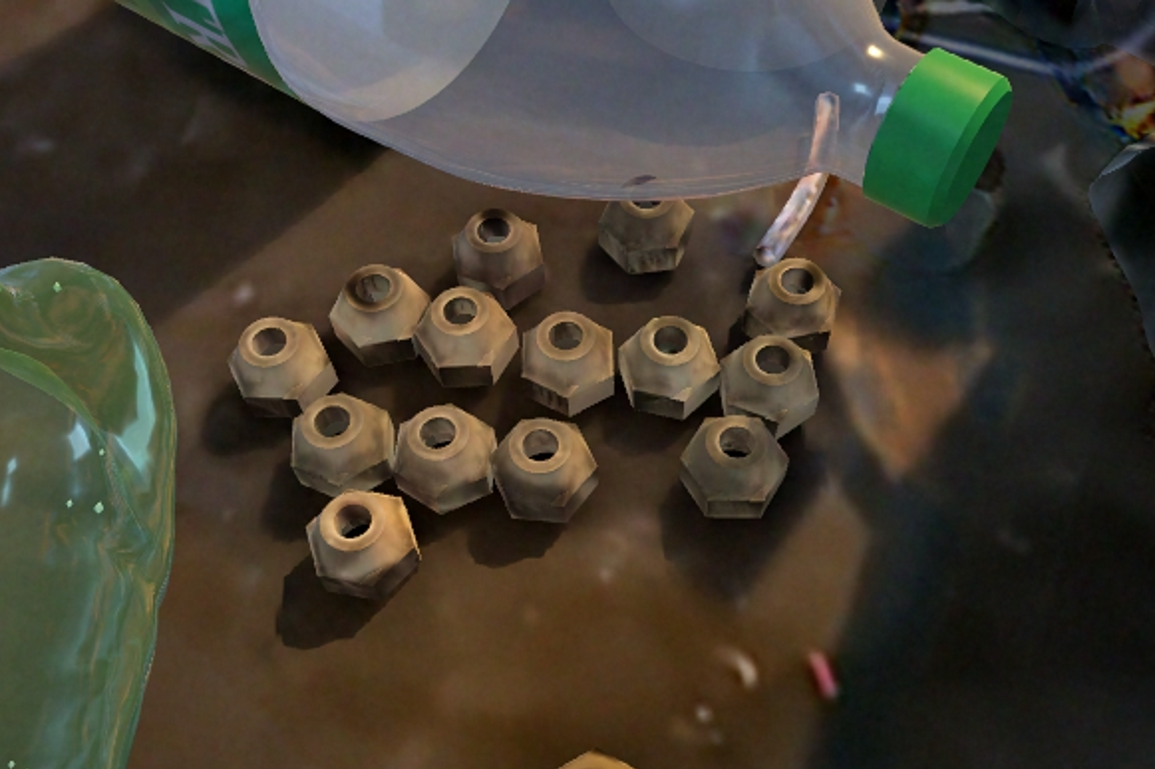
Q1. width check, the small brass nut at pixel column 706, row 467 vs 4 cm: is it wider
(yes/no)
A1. No

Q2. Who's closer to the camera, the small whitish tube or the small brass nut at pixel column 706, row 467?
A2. The small brass nut

